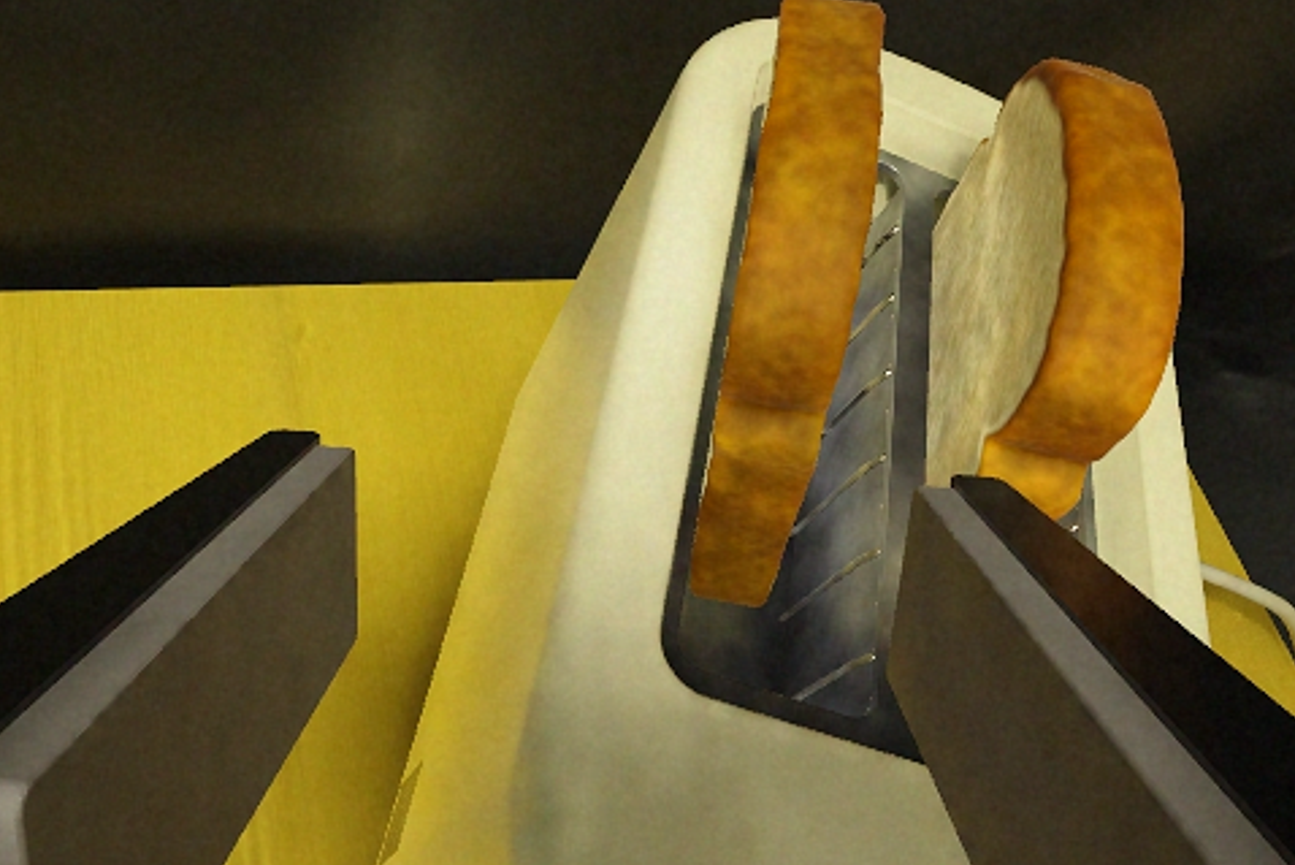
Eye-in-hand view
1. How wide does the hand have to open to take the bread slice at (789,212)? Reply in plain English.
Close to 1.7 cm.
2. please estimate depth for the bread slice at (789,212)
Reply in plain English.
Depth: 14.6 cm.
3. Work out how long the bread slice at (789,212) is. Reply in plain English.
close to 11.0 cm
